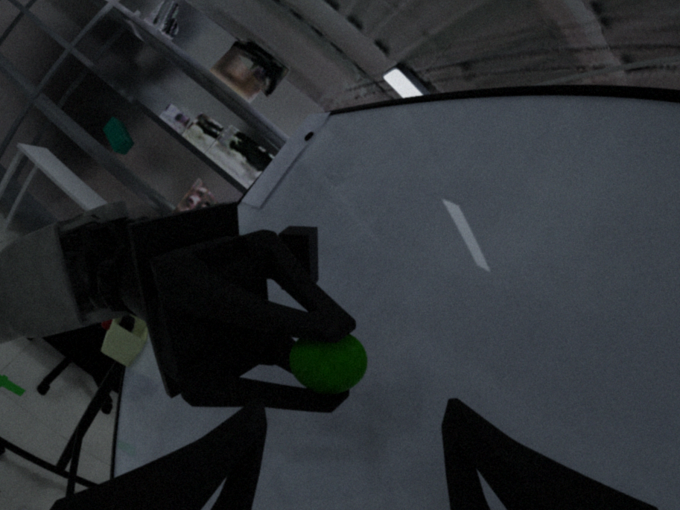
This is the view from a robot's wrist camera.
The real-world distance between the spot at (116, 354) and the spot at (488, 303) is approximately 34.4 in.
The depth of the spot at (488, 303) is 8.8 in.
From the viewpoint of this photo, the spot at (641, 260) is 6.0 in away.
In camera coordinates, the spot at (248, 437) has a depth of 3.4 in.
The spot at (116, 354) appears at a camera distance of 28.6 in.
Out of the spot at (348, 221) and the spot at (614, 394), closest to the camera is the spot at (614, 394).
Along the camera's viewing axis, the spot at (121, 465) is 18.3 in out.
